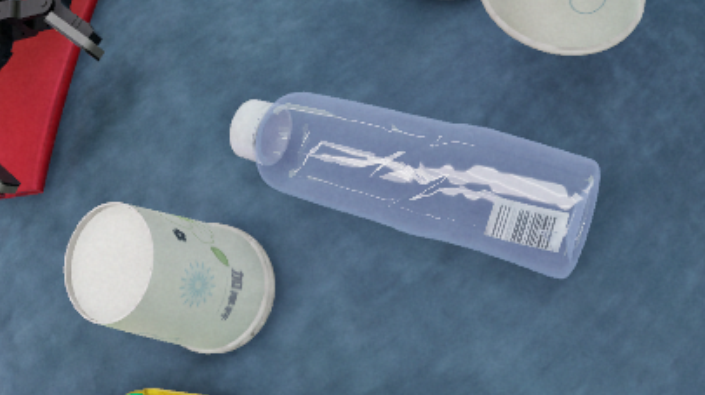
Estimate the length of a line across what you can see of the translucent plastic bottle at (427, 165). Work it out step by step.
Physical size ≈ 5.2 cm
Edge pixels: (407, 232), (441, 120)
Apparent size = √((441 - 407)² + (232 - 120)²) = 117 px
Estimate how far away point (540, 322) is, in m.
0.218
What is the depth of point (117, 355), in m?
0.276
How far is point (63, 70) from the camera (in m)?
0.360
